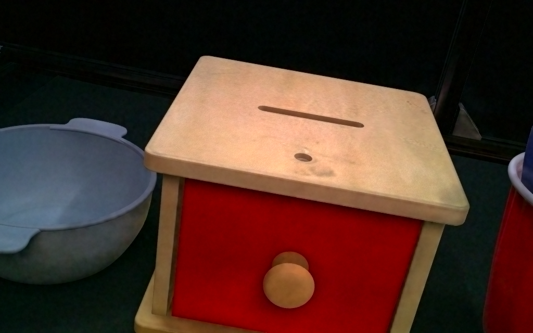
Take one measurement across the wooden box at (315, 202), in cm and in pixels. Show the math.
Physical span ≈ 14.1 cm
Endpoints: (161, 193), (468, 211)
Span in pixels = √((468 - 161)² + (211 - 193)²) = 308 px
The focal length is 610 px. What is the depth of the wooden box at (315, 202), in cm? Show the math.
Distance = focal length · physical span / span in pixels = 610 · 14.1 / 308 = 27.9 cm
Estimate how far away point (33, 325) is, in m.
0.317
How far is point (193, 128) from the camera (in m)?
0.301
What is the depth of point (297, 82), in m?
0.385
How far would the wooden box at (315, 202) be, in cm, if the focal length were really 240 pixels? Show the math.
Distance = focal length · physical span / span in pixels = 240 · 14.1 / 308 = 11.0 cm
